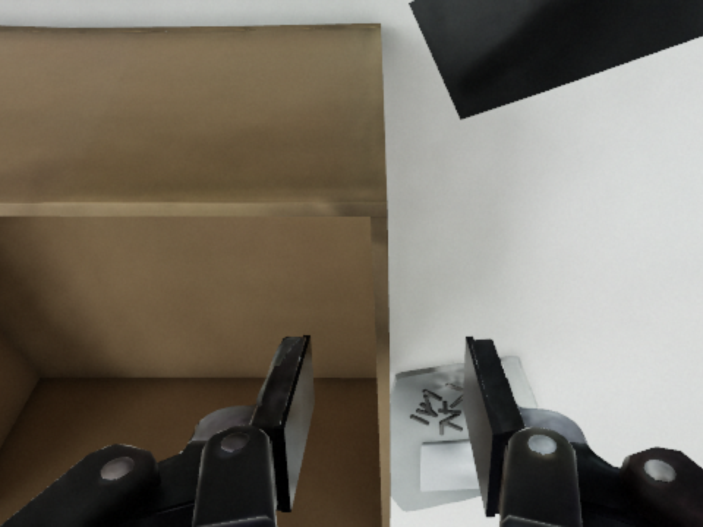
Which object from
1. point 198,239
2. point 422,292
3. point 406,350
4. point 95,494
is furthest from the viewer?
point 406,350

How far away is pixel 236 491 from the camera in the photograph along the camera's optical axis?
8.6 cm

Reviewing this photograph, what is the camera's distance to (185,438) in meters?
0.33

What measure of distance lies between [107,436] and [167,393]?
0.136 ft

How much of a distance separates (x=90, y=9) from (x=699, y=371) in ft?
1.28

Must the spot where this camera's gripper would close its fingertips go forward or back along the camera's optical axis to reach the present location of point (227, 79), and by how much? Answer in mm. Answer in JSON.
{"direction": "forward", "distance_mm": 28}

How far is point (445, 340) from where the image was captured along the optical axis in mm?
334

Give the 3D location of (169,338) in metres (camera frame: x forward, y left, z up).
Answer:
(0.339, 0.111, -0.046)

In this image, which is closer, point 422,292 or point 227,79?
point 227,79

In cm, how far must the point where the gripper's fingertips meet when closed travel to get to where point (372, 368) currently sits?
21.2

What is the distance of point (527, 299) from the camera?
0.30 metres

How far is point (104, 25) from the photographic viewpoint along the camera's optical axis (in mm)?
211

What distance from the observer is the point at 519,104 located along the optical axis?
0.22 m

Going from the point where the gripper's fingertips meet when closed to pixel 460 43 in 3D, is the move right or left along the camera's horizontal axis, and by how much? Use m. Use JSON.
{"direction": "right", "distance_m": 0.032}

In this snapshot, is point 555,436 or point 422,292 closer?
point 555,436

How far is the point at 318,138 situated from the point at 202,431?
0.08 metres

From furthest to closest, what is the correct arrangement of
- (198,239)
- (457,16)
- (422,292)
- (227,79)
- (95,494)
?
(422,292) > (198,239) > (457,16) > (227,79) > (95,494)

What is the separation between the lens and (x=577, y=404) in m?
0.38

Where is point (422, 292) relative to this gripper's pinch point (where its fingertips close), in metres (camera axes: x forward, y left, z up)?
(0.162, -0.031, 0.011)

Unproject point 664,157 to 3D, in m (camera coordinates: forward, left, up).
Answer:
(0.233, -0.140, 0.048)

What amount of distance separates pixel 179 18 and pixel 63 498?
0.18m

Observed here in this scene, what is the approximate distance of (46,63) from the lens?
185 millimetres

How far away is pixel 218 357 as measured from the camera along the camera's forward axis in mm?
351

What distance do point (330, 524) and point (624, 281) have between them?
20.8 centimetres

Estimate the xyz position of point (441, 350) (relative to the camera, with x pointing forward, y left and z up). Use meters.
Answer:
(0.342, -0.058, -0.056)

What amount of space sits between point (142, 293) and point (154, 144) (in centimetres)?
18.6

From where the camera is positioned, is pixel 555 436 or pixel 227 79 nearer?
pixel 555 436
